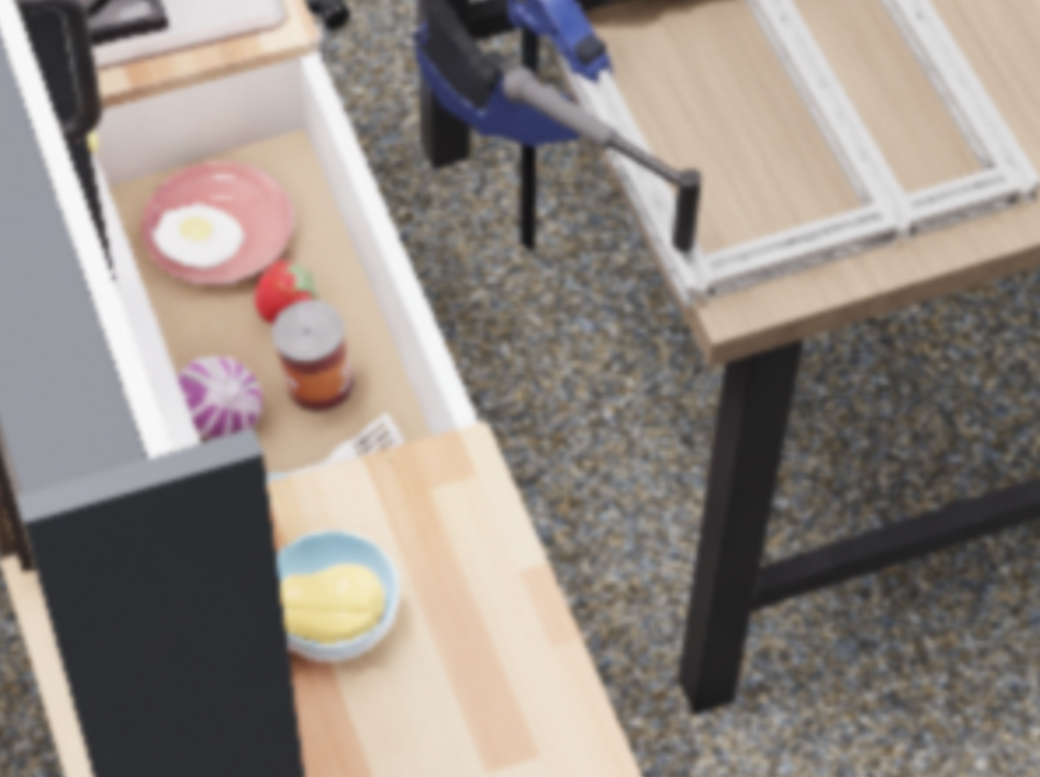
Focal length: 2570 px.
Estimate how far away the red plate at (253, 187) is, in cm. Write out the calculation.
Real size ≈ 10.0 cm
Edge pixels: (140, 222), (293, 222)
Size in the image = 293 - 140 = 153 px
Depth = focal length * real size / size in the image = 2570 * 10.0 / 153 = 168.0 cm
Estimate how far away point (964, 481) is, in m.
2.104
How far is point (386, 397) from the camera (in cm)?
161.1
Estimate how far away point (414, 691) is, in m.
1.400
